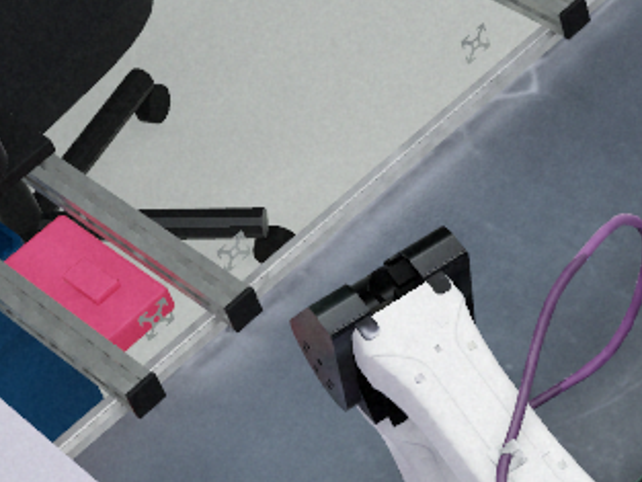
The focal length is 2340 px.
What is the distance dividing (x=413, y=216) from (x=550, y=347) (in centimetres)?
19.9

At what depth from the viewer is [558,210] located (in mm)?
1927

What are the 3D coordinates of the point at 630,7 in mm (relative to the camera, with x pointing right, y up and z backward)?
(275, 208, -2067)

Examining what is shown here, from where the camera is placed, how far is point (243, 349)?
1917 mm

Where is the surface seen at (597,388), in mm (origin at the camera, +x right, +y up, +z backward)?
(213, -114, -1792)

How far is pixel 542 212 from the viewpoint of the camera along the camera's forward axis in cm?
193.0

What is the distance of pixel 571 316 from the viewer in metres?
1.847

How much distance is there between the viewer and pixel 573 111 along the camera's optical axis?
1.999m

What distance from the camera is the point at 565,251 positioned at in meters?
1.895

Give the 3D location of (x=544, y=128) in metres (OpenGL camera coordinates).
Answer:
(0.191, 0.097, -1.995)

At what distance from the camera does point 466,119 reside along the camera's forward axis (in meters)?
2.032

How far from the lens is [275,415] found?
1861mm

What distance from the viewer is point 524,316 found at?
1860 mm

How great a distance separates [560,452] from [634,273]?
64.6 centimetres
